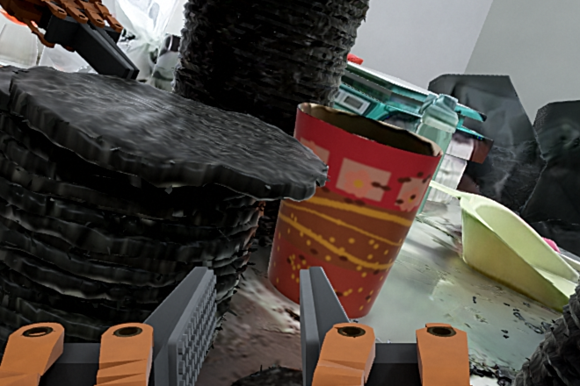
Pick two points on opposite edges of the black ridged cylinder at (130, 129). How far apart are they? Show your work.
True size ≈ 17.6 cm
Edge pixels: (9, 92), (317, 187)
Size in pixels = √((317 - 9)² + (187 - 92)²) = 322 px
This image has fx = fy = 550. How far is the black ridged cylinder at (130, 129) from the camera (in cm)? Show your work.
Depth = focal length · true size / size in pixels = 550 · 17.6 / 322 = 30.1 cm
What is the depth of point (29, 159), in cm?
31.3
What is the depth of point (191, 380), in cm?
14.2
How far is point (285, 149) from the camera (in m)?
0.382
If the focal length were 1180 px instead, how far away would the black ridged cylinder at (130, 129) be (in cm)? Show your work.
Depth = focal length · true size / size in pixels = 1180 · 17.6 / 322 = 64.5 cm
